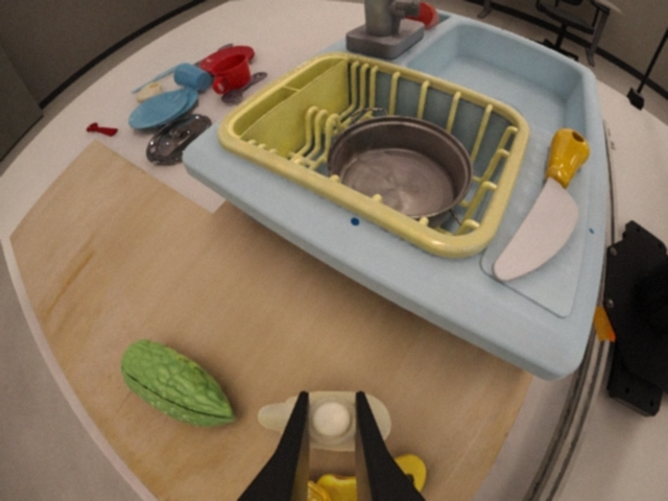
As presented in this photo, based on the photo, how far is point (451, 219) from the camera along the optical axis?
22.0cm

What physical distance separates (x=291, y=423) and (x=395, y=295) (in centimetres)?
7.5

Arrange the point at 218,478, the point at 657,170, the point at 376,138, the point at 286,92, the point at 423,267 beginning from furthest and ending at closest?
the point at 657,170
the point at 376,138
the point at 286,92
the point at 218,478
the point at 423,267

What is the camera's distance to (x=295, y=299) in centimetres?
22.2

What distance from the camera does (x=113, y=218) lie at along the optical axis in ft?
0.915

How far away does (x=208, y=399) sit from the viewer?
0.156 meters

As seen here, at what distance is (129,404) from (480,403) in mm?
258

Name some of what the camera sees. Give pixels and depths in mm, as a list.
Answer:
- grey faucet [390, 26]: 218 mm
- knife [563, 161]: 139 mm
- green bitter melon [207, 420]: 155 mm
- yellow dish rack [291, 125]: 213 mm
- red mug [229, 74]: 365 mm

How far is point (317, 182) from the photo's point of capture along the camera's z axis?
151 millimetres

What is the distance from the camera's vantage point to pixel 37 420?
772 mm

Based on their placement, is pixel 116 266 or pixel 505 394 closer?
pixel 505 394

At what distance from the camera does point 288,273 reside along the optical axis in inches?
9.17

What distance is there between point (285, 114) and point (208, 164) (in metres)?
0.065

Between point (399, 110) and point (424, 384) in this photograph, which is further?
point (399, 110)

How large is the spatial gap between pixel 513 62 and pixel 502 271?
0.348 m

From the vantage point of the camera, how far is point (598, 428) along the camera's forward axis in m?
0.155

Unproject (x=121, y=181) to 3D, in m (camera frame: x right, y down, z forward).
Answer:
(-0.258, -0.084, 0.308)

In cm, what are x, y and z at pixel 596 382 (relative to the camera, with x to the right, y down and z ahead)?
(19.8, 10.0, 15.9)
